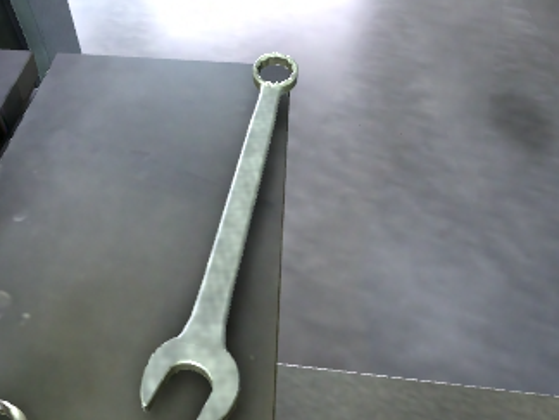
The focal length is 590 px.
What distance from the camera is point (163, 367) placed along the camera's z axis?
244 mm

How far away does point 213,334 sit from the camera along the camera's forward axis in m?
0.256

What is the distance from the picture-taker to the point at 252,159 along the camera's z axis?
32.6 cm

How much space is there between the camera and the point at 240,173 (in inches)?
12.53
